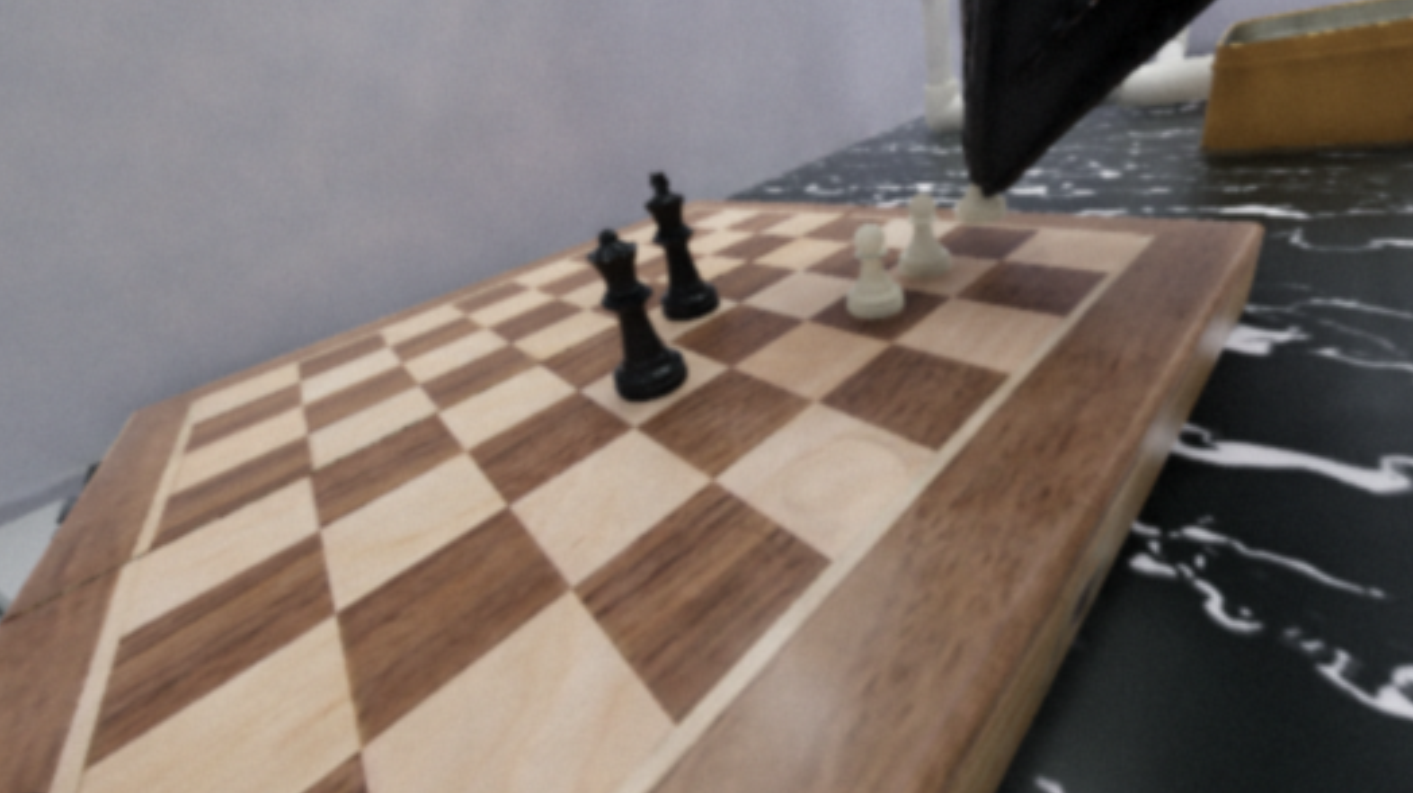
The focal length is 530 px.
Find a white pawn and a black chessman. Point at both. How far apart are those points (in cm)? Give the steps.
White pawn: at (918, 257), depth: about 16.6 cm
Black chessman: at (643, 365), depth: about 13.0 cm
Offset in the image plane: about 8.5 cm
Depth offset = 16.6 - 13.0 = 3.6 cm
Distance = sqrt(offset in the image plane^2 + depth offset^2) = sqrt(8.5^2 + 3.6^2) = 9.2 cm
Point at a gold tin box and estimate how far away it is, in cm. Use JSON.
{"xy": [1365, 52], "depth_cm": 25.2}
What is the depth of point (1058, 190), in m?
0.31
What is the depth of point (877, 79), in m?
0.68
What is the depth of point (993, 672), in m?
0.06
